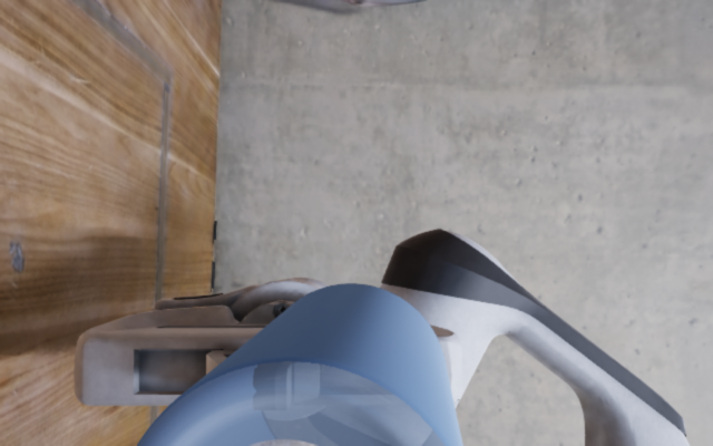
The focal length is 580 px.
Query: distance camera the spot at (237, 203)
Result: I'd estimate 35.6 inches.
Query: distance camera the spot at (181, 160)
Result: I'd estimate 28.9 inches.
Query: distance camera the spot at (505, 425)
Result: I'd estimate 34.0 inches.
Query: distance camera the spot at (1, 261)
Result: I'd estimate 15.0 inches.
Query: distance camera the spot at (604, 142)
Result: I'd estimate 35.6 inches.
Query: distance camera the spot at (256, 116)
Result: I'd estimate 36.1 inches.
